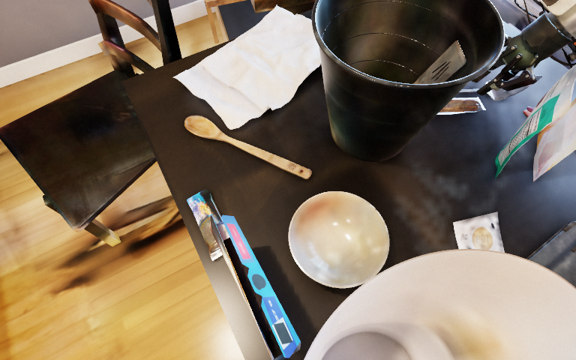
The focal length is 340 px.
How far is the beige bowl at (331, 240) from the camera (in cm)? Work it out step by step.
Physical size: about 16.5 cm
Opposite edges: (288, 239), (389, 239)
Size in pixels = 389 - 288 = 101 px
Distance = focal length * physical size / size in pixels = 340 * 16.5 / 101 = 55.5 cm
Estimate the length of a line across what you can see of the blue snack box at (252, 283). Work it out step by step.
Physical size: about 19.5 cm
Opposite edges: (222, 222), (289, 357)
Size in pixels = sqrt((289 - 222)^2 + (357 - 222)^2) = 151 px
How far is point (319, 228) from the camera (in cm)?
61.1
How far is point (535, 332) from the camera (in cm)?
29.6
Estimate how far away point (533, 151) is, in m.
0.70
